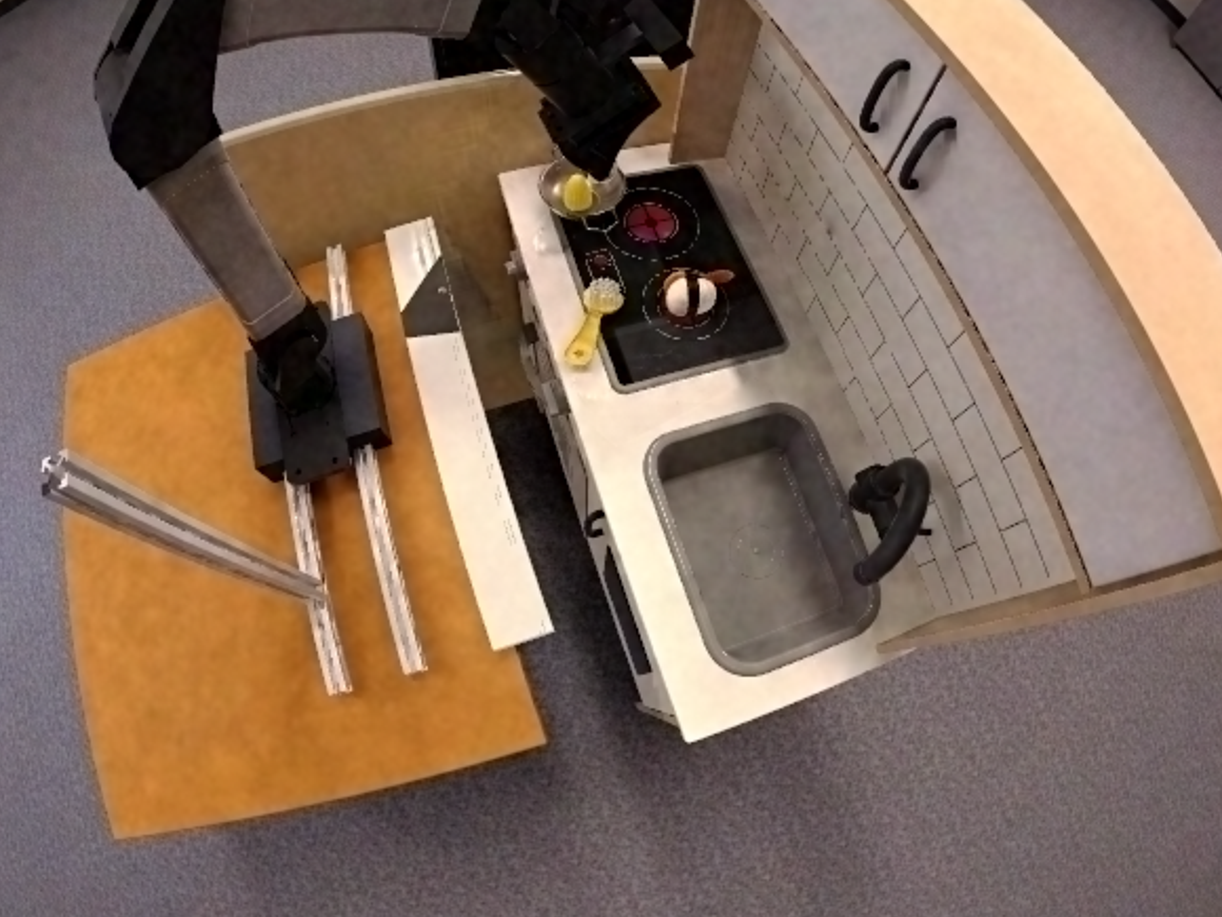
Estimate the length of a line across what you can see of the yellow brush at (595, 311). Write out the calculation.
Real size: about 9.5 cm
Edges: (567, 362), (613, 280)
Size in pixels = sqrt((613 - 567)^2 + (362 - 280)^2) = 94 px
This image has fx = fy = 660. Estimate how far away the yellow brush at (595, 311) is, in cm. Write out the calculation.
Depth = focal length * real size / size in pixels = 660 * 9.5 / 94 = 66.7 cm
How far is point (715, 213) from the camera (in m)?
0.71
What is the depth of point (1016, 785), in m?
1.17
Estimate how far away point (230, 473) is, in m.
0.61
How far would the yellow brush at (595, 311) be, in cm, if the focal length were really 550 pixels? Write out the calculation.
Depth = focal length * real size / size in pixels = 550 * 9.5 / 94 = 55.6 cm
